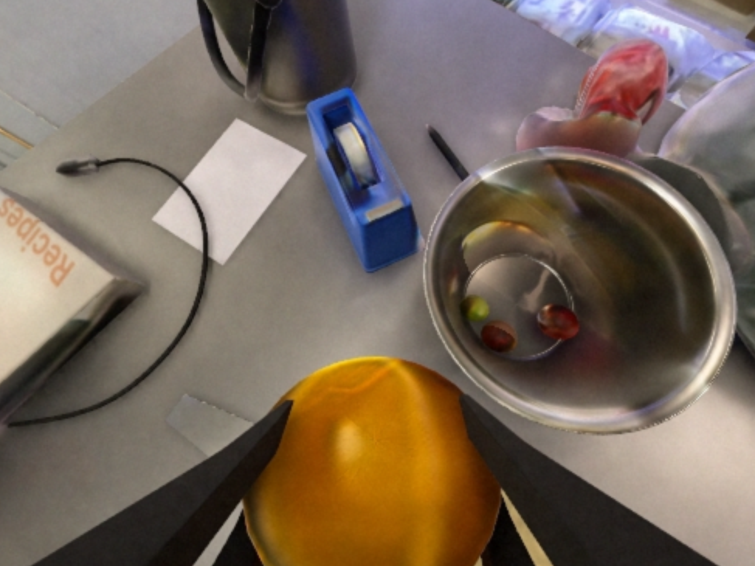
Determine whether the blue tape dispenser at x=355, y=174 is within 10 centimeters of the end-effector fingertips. nope
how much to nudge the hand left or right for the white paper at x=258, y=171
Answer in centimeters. Approximately 14.1 centimeters left.
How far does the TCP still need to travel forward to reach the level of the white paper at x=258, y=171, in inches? Looks like 11.0 inches.
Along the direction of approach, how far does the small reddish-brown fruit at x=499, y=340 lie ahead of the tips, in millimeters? 129 millimeters in the pointing direction.
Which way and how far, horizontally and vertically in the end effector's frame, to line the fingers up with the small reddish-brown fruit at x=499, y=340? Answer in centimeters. The gripper should go 9.6 centimeters right and 5.2 centimeters down.
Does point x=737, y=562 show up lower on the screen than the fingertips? Yep.
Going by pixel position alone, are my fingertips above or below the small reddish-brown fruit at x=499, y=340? The fingertips appear below the small reddish-brown fruit at x=499, y=340 in the camera image.
